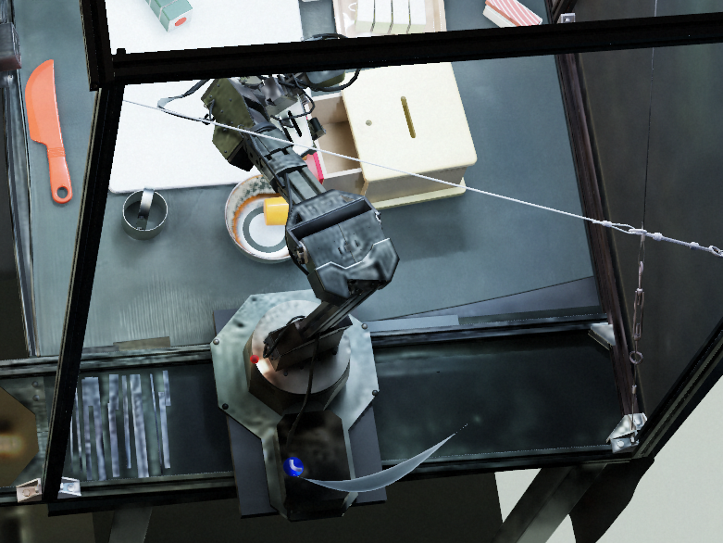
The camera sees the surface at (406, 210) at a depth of 361 cm.
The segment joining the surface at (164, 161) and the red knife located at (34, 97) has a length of 19 cm.
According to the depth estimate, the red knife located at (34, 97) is 359 cm from the camera.
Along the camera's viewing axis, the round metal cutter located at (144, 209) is 349 cm out.
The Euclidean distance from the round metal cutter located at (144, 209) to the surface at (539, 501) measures 76 cm.
